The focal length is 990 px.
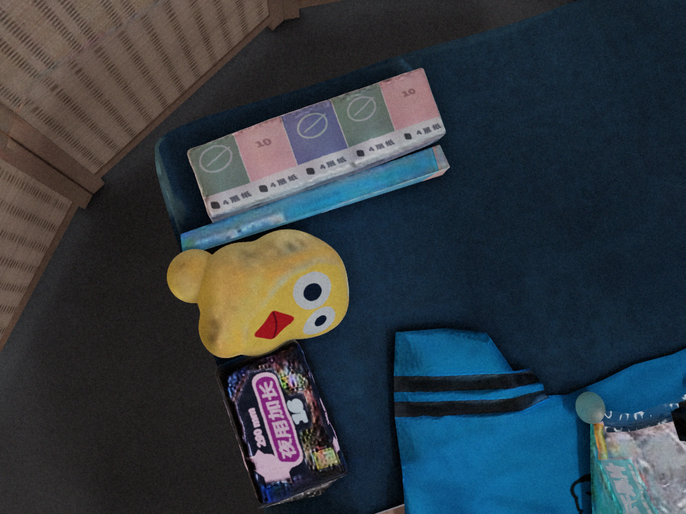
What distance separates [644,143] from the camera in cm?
109.9

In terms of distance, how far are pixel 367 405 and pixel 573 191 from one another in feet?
1.06

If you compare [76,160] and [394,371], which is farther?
[76,160]

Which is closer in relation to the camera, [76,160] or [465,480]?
[465,480]

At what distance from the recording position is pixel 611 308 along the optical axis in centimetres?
108.1

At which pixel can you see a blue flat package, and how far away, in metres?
[335,191], 1.042 metres

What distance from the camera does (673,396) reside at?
1.07 m

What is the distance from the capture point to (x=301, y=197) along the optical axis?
3.411ft

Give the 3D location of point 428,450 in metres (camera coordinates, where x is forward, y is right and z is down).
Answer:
(1.047, 0.090, 0.204)

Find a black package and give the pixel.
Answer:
(291, 429)

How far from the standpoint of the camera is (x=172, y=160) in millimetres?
1082

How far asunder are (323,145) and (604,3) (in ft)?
1.19

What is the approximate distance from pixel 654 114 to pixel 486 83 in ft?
0.62

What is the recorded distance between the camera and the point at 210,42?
5.597ft

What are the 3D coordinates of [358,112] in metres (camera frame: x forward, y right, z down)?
(1.041, 0.016, -0.152)

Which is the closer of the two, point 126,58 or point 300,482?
point 300,482

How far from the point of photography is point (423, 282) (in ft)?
3.54

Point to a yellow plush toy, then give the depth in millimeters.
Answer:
[264, 303], 972 millimeters

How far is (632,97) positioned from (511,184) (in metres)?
0.17

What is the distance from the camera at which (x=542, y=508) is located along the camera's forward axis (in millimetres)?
1054
